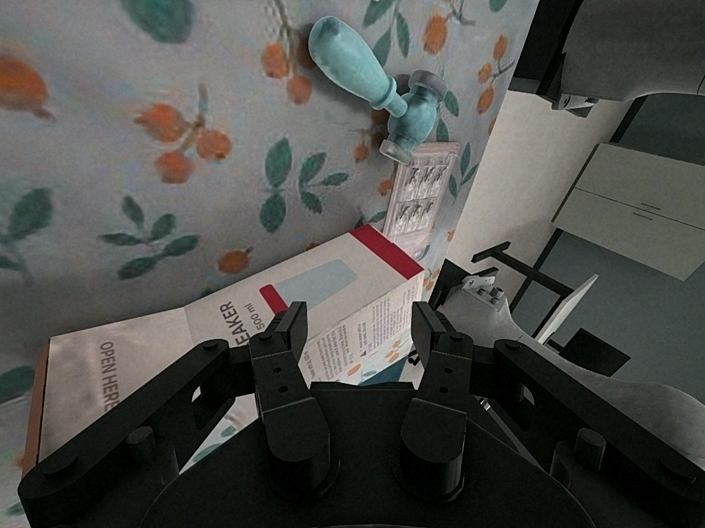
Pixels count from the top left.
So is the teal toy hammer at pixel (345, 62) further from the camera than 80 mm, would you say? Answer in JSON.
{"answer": true}
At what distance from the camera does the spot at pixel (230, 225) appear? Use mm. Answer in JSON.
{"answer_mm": 228}
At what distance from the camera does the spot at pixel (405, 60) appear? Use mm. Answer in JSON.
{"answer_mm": 243}
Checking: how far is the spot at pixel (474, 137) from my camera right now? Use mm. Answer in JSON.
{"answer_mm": 360}
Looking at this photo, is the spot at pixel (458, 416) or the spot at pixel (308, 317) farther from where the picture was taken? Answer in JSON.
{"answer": "spot at pixel (308, 317)"}
